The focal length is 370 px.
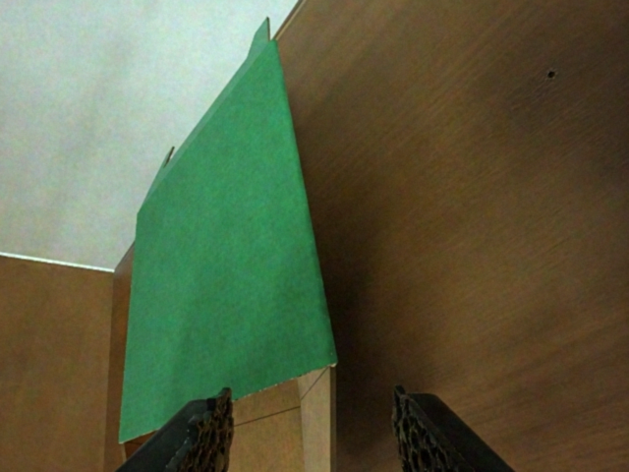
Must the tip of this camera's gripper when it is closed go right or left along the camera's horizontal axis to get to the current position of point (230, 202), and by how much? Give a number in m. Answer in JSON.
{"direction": "left", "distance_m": 0.056}

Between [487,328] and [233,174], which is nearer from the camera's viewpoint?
[487,328]

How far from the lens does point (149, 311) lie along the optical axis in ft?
1.000

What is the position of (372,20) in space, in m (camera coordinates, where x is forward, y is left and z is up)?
(0.294, -0.046, 0.170)

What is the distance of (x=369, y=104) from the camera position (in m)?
0.275

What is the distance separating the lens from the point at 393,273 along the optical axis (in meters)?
0.225

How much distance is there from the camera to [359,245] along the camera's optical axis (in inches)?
9.87

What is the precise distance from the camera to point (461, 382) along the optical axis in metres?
0.181

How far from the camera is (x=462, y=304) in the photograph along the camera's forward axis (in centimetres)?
19.0

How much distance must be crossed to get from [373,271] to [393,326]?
0.037 metres

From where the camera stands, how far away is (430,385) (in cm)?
19.2

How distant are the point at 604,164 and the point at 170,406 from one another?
270 mm

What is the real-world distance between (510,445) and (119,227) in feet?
1.954

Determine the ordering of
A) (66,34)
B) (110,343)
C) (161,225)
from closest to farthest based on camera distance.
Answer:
1. (161,225)
2. (66,34)
3. (110,343)

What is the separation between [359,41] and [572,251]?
0.228 metres

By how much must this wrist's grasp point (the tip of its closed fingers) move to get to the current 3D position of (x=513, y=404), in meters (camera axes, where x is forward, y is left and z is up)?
(0.071, -0.086, -0.030)

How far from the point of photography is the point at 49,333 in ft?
1.807

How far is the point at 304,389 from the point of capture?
0.232m

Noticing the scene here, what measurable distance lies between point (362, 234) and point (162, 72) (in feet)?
1.044

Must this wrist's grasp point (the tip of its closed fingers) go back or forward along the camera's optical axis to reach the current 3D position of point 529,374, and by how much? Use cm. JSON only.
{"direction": "forward", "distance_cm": 6.9}

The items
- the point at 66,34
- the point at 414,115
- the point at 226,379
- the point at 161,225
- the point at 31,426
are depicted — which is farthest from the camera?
the point at 31,426

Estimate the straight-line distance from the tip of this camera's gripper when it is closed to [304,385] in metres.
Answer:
0.147

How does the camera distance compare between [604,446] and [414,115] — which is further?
[414,115]

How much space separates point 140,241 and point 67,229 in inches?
11.43

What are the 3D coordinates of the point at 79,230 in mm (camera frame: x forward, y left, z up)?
(577, 364, 8)

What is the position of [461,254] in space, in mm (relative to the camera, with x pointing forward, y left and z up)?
(196, -77, -10)

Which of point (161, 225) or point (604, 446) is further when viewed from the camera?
point (161, 225)
